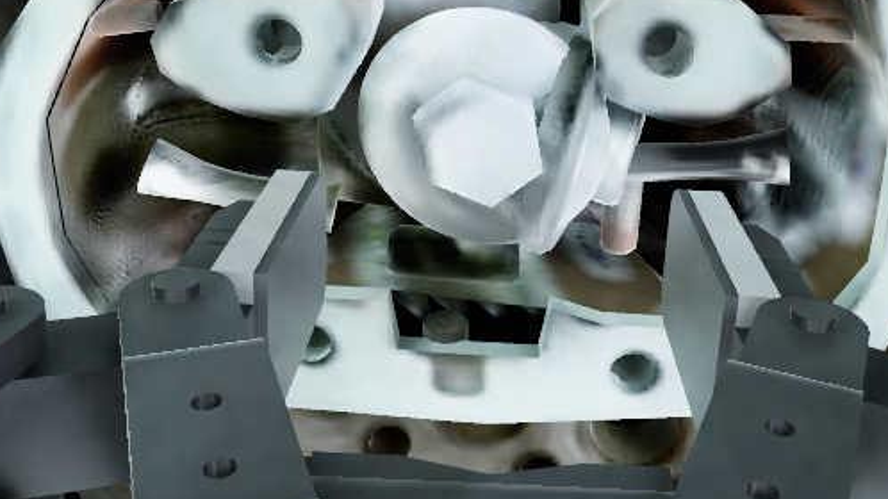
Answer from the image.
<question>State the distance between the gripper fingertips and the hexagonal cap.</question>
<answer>2.9 cm.</answer>
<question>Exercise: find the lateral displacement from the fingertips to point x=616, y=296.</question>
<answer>2.1 cm to the right.</answer>
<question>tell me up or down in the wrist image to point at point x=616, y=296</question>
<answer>Down.</answer>
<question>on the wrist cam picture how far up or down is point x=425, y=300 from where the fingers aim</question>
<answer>3.4 cm down.</answer>
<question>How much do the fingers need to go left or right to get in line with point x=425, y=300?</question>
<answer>1.5 cm to the left.</answer>
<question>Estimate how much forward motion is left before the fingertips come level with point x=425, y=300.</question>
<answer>4.8 cm.</answer>
